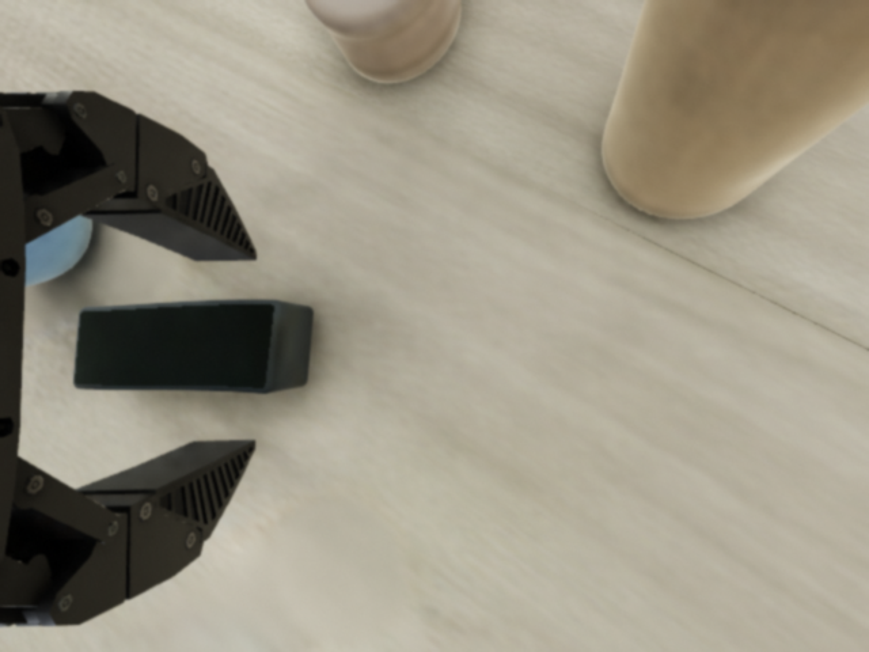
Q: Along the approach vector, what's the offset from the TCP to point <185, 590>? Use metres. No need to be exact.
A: 0.04 m
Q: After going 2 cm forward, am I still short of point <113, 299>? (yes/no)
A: yes
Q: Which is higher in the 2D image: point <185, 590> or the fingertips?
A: the fingertips
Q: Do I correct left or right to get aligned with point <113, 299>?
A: left
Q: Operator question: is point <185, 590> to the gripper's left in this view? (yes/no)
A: yes
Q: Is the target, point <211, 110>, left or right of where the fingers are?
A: left
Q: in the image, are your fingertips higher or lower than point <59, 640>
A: higher
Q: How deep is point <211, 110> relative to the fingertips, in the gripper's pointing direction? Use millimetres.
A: 34 mm
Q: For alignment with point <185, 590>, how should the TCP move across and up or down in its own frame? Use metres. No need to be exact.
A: 0.04 m left, then 0.13 m down
